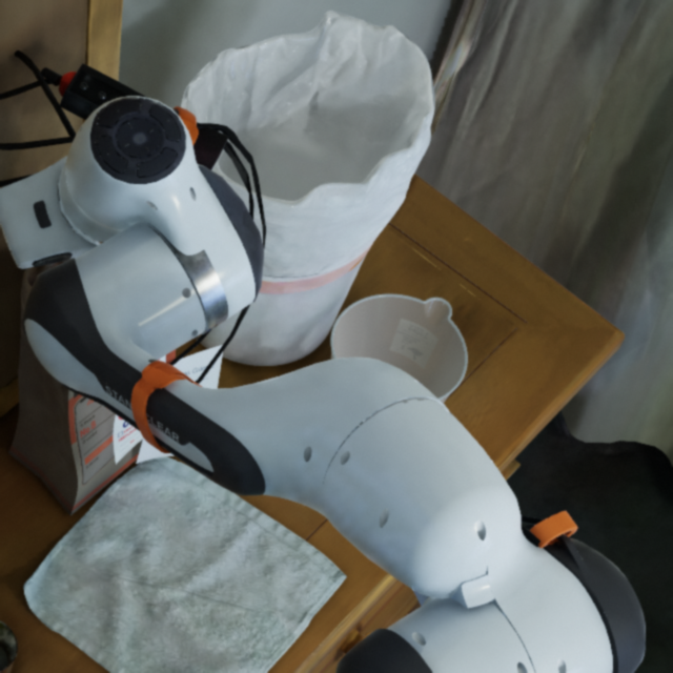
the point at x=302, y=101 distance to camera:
2.24 meters.
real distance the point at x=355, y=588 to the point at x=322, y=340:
0.27 meters.
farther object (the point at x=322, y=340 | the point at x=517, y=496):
The point at x=517, y=496.
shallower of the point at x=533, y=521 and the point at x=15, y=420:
The point at x=533, y=521.
